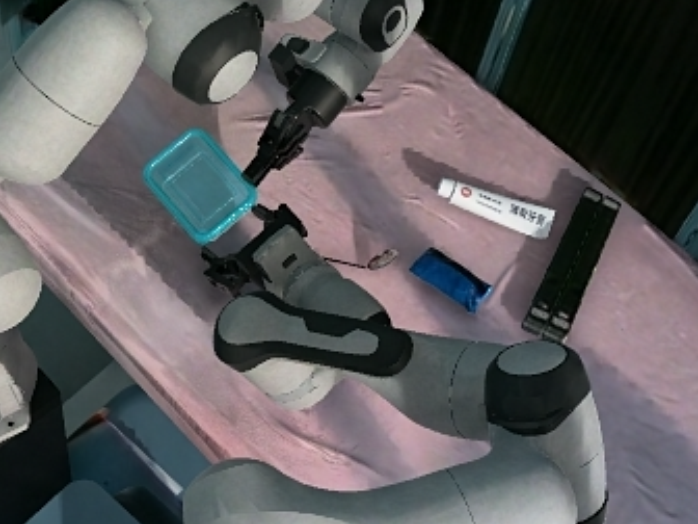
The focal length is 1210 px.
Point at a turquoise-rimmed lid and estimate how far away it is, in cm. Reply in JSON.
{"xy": [192, 188], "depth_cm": 165.7}
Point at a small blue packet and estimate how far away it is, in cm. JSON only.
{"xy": [470, 290], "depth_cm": 169.1}
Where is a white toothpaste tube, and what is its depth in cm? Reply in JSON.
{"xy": [512, 217], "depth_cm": 178.9}
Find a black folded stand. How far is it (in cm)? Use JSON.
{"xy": [539, 321], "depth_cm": 168.8}
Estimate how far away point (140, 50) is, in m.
1.205
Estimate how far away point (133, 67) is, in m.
1.210
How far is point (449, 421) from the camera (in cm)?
132.4
